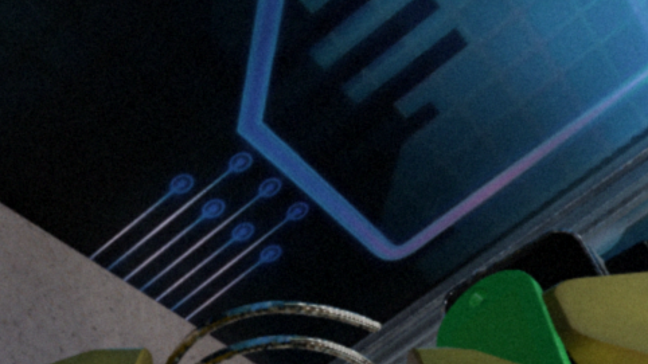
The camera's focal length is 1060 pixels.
Estimate the camera's range to the metal split ring at x=284, y=306.
[A] 13 cm
[B] 9 cm
Answer: B
I'm wondering how far the spot at x=241, y=129 is from the spot at x=403, y=50.
[A] 34 cm
[B] 12 cm
[C] 20 cm
[D] 58 cm
Answer: B
whether the spot at x=120, y=301 is farther from the viewer than the spot at x=511, y=349
[A] Yes
[B] No
Answer: A
Give me the range from the camera to the spot at x=403, y=50.
[A] 72 cm
[B] 144 cm
Answer: A
